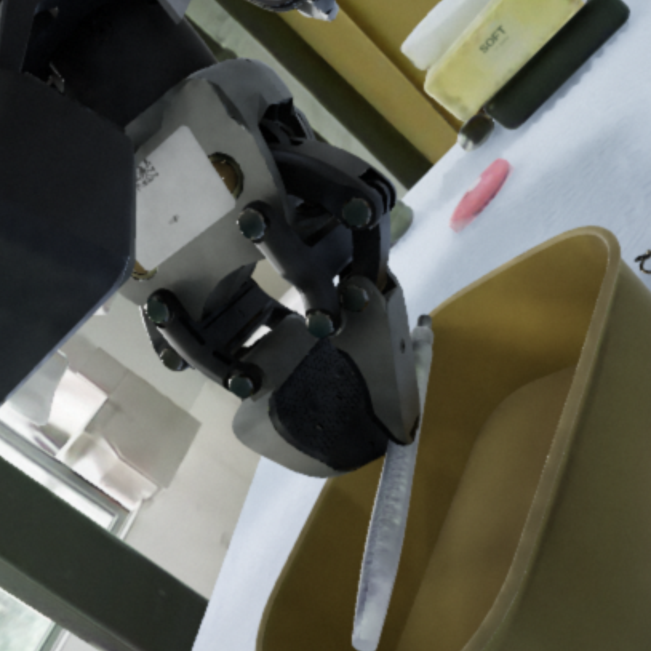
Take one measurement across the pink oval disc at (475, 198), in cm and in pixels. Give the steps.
Real span ≈ 6.1 cm
Edges: (452, 228), (506, 161)
Apparent span = √((506 - 452)² + (228 - 161)²) = 86 px
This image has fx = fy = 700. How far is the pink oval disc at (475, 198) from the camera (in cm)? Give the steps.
Depth = focal length · real span / apparent span = 700 · 6.1 / 86 = 49.7 cm
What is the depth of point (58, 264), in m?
0.095
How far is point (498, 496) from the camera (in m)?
0.268
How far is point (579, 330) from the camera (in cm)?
26.9
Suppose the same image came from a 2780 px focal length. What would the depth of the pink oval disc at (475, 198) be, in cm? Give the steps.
Depth = focal length · real span / apparent span = 2780 · 6.1 / 86 = 197.2 cm
